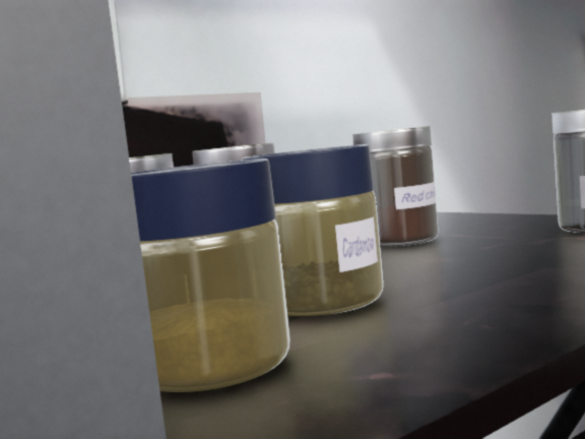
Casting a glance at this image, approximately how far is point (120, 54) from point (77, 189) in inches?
32.52

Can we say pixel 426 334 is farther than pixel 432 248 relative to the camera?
No

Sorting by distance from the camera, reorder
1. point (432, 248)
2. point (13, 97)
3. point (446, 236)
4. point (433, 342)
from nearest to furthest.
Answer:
point (13, 97), point (433, 342), point (432, 248), point (446, 236)

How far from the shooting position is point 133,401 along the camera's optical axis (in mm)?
205

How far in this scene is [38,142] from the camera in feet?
0.607

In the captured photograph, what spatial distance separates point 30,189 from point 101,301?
1.51 inches

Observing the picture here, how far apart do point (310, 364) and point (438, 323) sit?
0.090 meters

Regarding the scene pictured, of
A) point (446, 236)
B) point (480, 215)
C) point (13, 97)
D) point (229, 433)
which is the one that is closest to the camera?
point (13, 97)

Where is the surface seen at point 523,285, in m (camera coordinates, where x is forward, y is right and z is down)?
(0.459, 0.157, 0.045)

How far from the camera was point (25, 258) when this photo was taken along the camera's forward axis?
184 millimetres

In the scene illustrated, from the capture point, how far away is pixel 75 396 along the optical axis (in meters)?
0.193

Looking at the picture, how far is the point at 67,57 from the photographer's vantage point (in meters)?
0.189

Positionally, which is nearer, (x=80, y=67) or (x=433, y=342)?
(x=80, y=67)

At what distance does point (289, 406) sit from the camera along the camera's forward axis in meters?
0.289

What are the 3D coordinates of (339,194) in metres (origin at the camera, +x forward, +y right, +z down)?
(0.422, 0.030, -0.016)

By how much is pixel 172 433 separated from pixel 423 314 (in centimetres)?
19.1

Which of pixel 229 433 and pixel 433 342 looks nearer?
pixel 229 433

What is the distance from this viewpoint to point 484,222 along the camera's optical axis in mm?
761

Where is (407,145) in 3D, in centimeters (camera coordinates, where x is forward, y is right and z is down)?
(64.6, 11.1, -7.1)

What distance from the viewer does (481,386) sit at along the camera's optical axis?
0.954ft

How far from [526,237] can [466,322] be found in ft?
0.930

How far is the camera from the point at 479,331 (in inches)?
14.43

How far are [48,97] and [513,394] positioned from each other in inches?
8.88
